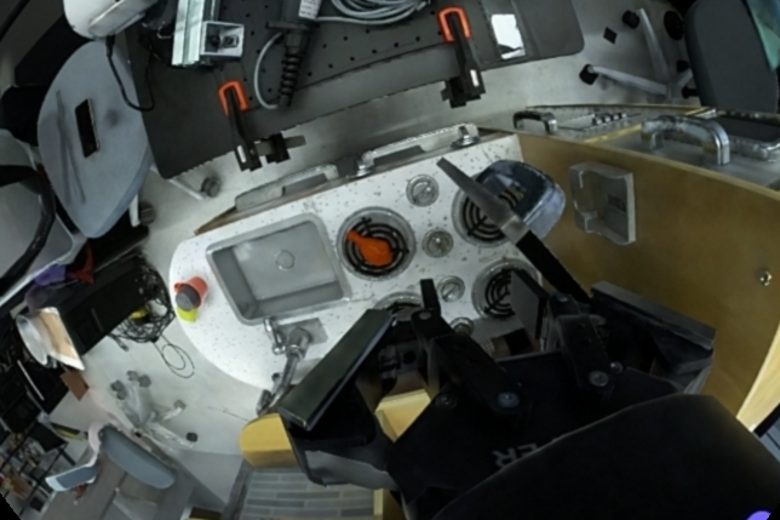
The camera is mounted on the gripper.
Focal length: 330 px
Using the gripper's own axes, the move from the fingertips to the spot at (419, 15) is 13 millimetres to the left, 221 millimetres up and 204 millimetres forward.
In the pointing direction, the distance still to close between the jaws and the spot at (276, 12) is 201 millimetres.
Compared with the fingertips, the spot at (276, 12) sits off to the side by 176 millimetres to the left.
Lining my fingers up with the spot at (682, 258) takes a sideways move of 192 millimetres to the right.
